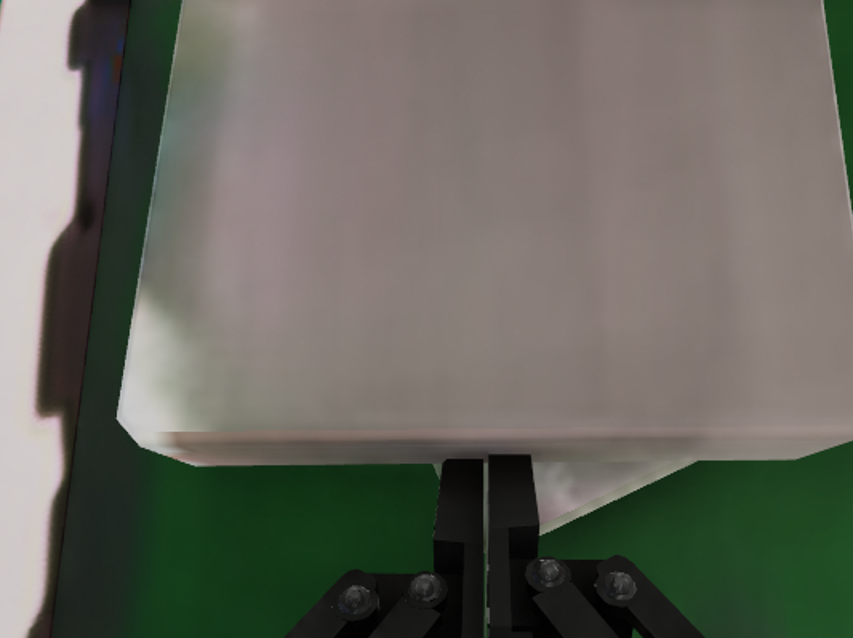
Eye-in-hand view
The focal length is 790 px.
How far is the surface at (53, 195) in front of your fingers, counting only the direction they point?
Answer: 0.100m.
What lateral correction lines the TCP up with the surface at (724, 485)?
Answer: Right 0.062m.
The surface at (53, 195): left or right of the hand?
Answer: Left.
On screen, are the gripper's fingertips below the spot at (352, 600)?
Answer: No.
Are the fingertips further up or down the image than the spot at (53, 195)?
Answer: Down.
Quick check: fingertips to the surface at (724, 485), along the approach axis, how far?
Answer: 0.039m.
